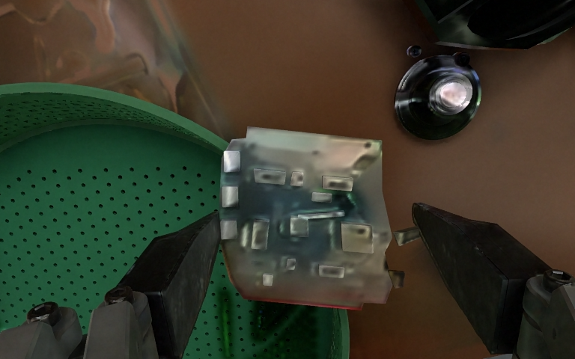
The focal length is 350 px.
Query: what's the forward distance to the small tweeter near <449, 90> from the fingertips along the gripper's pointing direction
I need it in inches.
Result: Approximately 2.0 inches.
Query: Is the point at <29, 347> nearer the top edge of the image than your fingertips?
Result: No.
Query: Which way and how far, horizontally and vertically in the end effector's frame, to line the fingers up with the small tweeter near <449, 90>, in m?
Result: Right 0.067 meters / up 0.042 meters.
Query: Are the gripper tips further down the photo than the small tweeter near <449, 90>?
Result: Yes.
